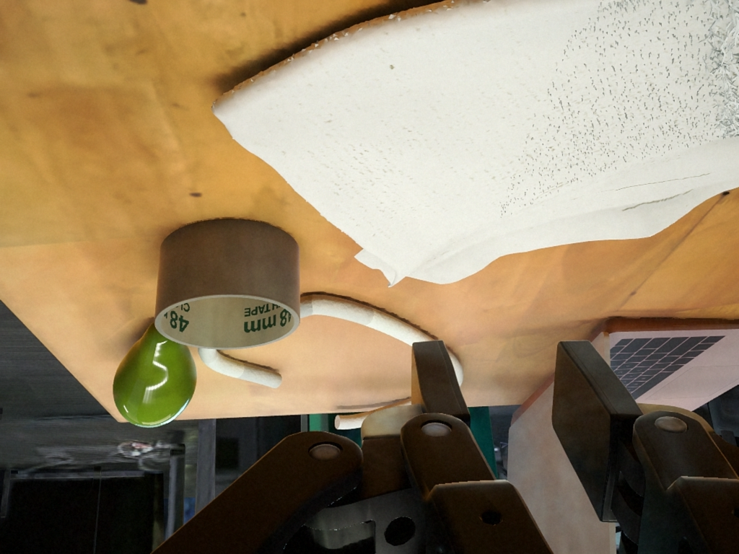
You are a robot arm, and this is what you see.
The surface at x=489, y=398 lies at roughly 0.813m from the camera.
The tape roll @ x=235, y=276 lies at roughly 0.419m from the camera.
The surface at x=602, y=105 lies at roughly 0.342m from the camera.
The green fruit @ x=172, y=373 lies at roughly 0.565m from the camera.
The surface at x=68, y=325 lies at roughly 0.563m from the camera.
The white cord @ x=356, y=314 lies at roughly 0.545m from the camera.
